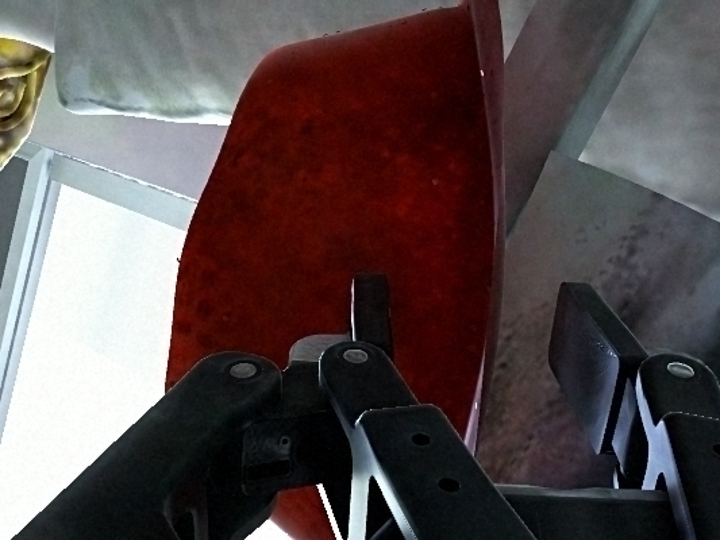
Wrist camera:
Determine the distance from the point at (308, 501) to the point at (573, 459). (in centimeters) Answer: It comes to 8.2 centimeters.
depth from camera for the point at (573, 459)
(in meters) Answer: Its depth is about 0.192 meters.
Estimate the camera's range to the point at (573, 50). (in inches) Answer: I'd say 9.4 inches.
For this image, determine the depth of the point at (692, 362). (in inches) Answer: It's about 4.9 inches away.
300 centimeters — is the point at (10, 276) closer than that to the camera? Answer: yes
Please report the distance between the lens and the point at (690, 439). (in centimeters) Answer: 9.8 centimeters, roughly.
